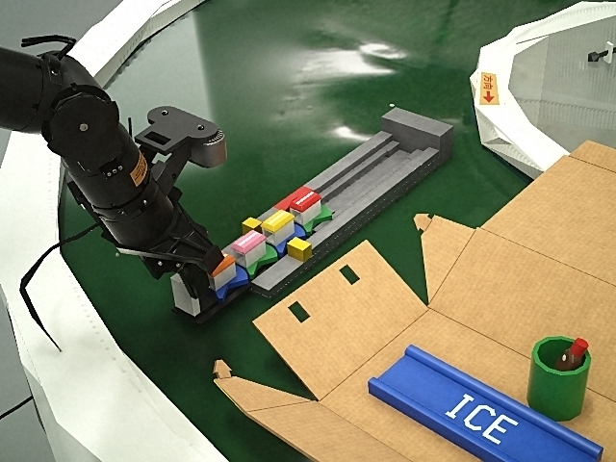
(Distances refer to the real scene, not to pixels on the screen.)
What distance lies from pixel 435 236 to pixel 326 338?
6.61 inches

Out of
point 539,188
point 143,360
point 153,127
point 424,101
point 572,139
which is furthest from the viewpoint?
point 572,139

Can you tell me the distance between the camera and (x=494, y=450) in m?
0.750

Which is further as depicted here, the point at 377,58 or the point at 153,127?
the point at 377,58

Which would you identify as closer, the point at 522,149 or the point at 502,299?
the point at 502,299

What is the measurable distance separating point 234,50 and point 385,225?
0.510 metres

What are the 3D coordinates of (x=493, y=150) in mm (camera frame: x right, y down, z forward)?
(222, -96, 1139)

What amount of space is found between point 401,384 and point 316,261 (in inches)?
8.05

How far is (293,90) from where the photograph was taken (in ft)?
4.299

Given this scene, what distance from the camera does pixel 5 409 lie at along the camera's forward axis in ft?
6.470

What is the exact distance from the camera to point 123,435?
0.759 meters

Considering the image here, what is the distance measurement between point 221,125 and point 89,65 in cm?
22.9

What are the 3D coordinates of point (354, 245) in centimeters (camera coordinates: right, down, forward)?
(5.0, 1.6, 101.2)

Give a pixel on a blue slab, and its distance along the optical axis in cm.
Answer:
(462,412), 79.3 cm

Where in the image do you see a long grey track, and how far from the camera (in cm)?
[374, 181], 110.2 cm

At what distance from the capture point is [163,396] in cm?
79.7

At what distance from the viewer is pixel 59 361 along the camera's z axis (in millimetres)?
834

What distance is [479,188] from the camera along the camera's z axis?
1090 mm

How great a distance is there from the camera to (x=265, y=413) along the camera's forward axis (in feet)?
2.501
